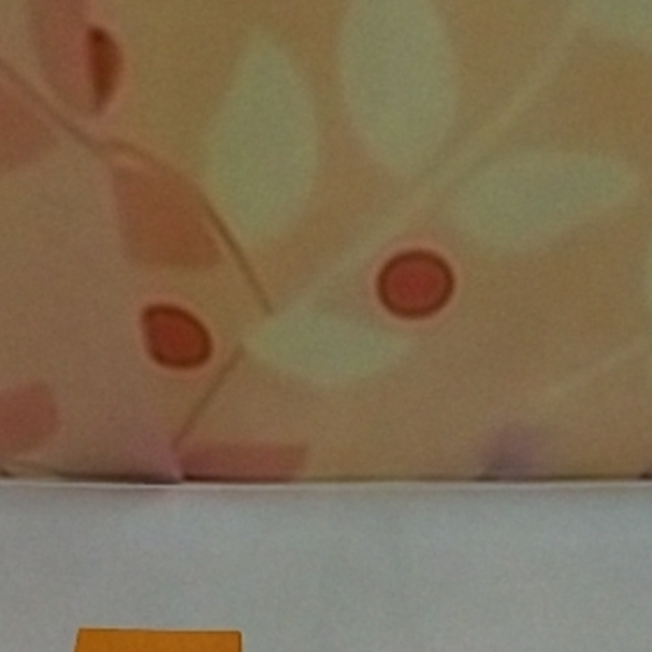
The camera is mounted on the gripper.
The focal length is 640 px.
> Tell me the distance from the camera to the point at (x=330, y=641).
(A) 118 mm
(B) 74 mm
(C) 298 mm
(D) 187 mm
D
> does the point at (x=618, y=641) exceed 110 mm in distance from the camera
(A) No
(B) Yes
B
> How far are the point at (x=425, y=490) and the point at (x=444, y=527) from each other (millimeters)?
20 mm
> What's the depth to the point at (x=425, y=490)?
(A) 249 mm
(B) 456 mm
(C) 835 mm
A
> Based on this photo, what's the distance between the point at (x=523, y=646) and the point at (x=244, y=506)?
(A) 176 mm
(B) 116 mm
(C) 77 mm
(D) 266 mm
B
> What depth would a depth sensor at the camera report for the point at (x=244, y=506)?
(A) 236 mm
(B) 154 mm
A
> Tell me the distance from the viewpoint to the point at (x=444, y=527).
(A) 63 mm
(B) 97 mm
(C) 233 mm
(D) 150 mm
C
